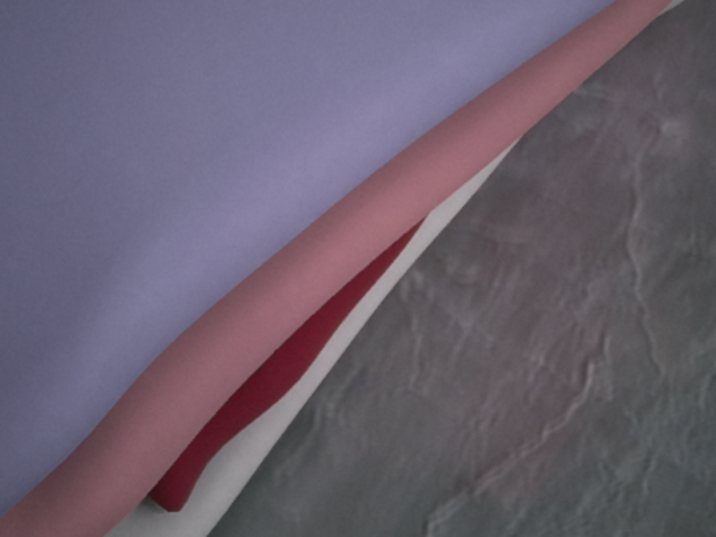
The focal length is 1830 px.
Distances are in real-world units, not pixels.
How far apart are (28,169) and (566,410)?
127 millimetres

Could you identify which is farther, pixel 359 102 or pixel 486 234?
pixel 486 234

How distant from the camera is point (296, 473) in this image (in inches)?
15.17

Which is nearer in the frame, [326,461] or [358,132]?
[358,132]

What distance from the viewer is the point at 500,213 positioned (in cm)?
40.9

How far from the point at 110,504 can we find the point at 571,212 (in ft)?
0.43

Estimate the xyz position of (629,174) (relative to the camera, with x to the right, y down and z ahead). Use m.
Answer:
(0.062, -0.021, 0.414)

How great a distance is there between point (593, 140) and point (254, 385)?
0.346ft

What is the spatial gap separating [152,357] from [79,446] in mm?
21

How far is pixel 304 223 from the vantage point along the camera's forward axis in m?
0.35

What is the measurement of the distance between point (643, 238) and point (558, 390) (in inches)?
1.63

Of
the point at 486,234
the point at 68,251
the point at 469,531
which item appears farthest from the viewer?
the point at 486,234

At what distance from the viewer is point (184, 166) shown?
34.0 cm

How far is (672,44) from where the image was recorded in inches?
16.82

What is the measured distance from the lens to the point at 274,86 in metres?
0.35

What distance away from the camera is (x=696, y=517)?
0.38m

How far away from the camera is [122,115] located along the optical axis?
34.6cm

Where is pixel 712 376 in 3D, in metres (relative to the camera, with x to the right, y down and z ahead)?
(0.077, 0.024, 0.396)

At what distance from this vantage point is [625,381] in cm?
39.5

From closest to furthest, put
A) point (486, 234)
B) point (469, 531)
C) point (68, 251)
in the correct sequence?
point (68, 251), point (469, 531), point (486, 234)

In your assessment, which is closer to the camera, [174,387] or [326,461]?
[174,387]

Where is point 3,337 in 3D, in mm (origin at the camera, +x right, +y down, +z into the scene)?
(-64, 12, 331)
